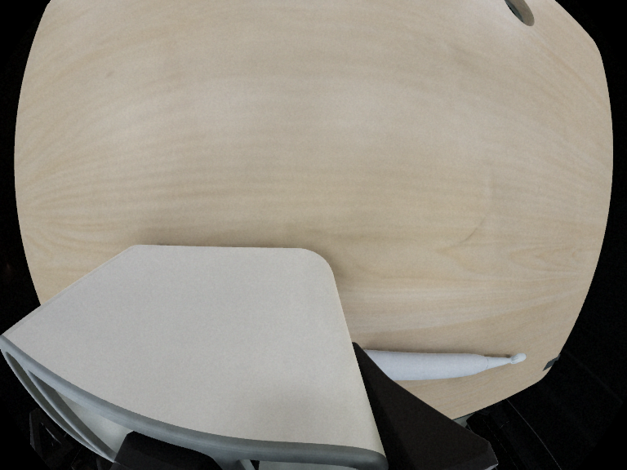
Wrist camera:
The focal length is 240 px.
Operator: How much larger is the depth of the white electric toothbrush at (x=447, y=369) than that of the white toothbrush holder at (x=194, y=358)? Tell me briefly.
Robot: Roughly 117 millimeters.
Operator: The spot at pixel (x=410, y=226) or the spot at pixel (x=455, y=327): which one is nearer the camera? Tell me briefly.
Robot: Going with the spot at pixel (x=410, y=226).
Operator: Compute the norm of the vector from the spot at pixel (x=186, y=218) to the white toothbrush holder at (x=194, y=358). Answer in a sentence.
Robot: That's roughly 117 millimeters.
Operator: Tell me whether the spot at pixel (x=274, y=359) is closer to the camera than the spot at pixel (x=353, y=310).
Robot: Yes
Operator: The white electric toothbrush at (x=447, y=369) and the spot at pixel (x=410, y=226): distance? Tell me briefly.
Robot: Around 135 millimeters.
